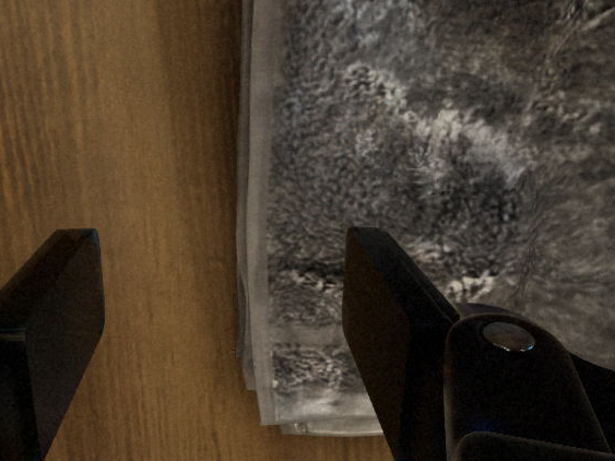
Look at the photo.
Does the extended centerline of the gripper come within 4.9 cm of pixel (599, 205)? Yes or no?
No
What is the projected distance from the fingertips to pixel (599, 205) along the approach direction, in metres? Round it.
0.04
